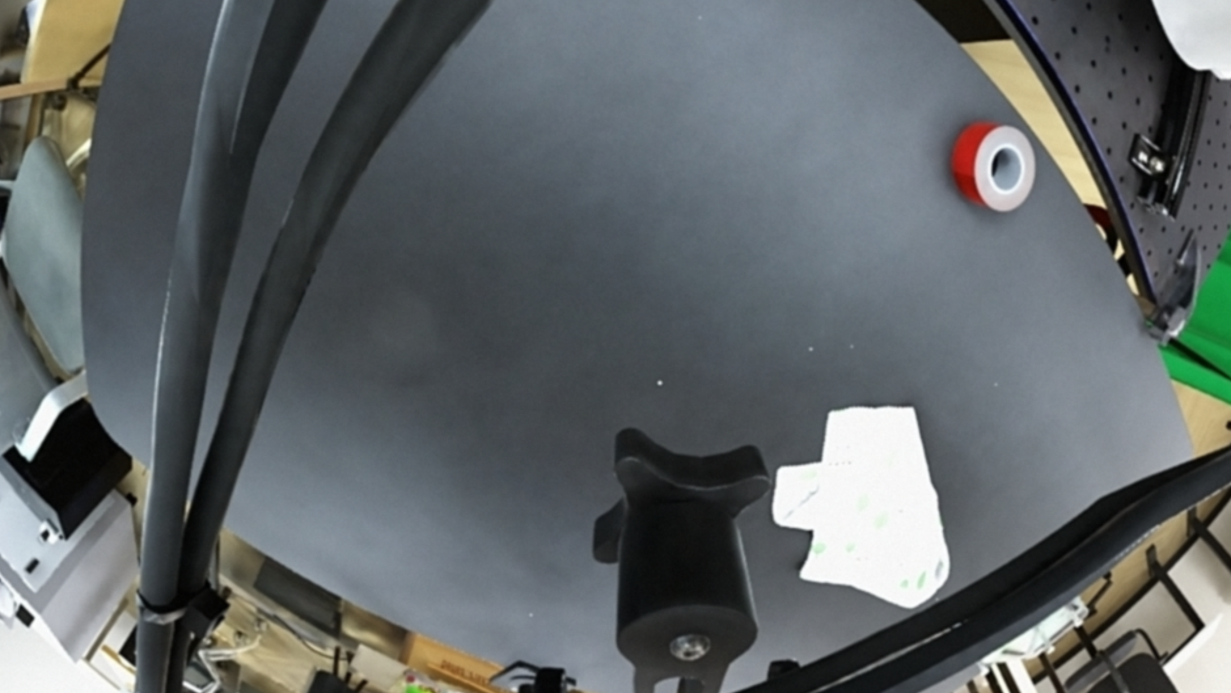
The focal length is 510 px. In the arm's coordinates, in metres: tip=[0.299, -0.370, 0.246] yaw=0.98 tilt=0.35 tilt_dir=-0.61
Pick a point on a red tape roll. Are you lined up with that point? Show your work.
Red tape roll: pixel (1015, 189)
Spot straight below the gripper: (645, 341)
Error right in the image ≈ 0.223 m
Error up in the image ≈ 0.111 m
Image right, in the arm's axes = (cos(yaw), sin(yaw)) = (cos(0.98), sin(0.98)) = (0.557, 0.830)
Image up, in the arm's axes = (-sin(yaw), cos(yaw)) = (-0.830, 0.557)
Move = error right × image right + error up × image up = 0.223 × (0.557, 0.830) + 0.111 × (-0.830, 0.557) = (0.032, 0.247) m
Target = tip + move = (0.299, -0.370) + (0.032, 0.247) = (0.331, -0.123) m
Length of the move = √(0.032² + 0.247²) = 0.249 m
Lined up (within 0.02 m)? 0.249 ≥ 0.02, so no
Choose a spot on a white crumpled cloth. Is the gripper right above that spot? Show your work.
White crumpled cloth: pixel (893, 535)
Spot straight below the gripper: (645, 341)
Error right in the image ≈ 0.203 m
Error up in the image ≈ -0.163 m
Image right, in the arm's axes = (cos(yaw), sin(yaw)) = (cos(0.98), sin(0.98)) = (0.557, 0.830)
Image up, in the arm's axes = (-sin(yaw), cos(yaw)) = (-0.830, 0.557)
Move = error right × image right + error up × image up = 0.203 × (0.557, 0.830) + (-0.163) × (-0.830, 0.557) = (0.248, 0.078) m
Target = tip + move = (0.299, -0.370) + (0.248, 0.078) = (0.547, -0.292) m
Length of the move = √(0.248² + 0.078²) = 0.260 m
Lined up (within 0.02 m)? 0.260 ≥ 0.02, so no
